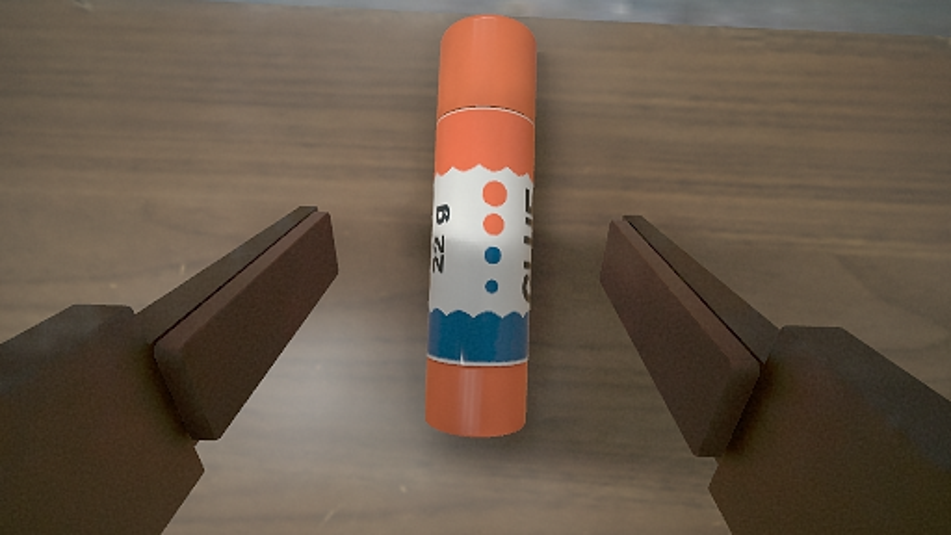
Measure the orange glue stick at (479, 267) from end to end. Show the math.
True size ≈ 7.9 cm
Opposite edges: (474, 436), (485, 106)
Size in the image = √((485 - 474)² + (436 - 106)²) = 330 px
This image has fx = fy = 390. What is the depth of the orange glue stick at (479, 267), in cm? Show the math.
Depth = focal length · true size / size in the image = 390 · 7.9 / 330 = 9.3 cm
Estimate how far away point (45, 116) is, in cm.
12.5
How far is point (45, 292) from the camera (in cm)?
12.2
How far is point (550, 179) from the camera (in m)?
0.122
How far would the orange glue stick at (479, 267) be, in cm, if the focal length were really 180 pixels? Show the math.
Depth = focal length · true size / size in the image = 180 · 7.9 / 330 = 4.3 cm
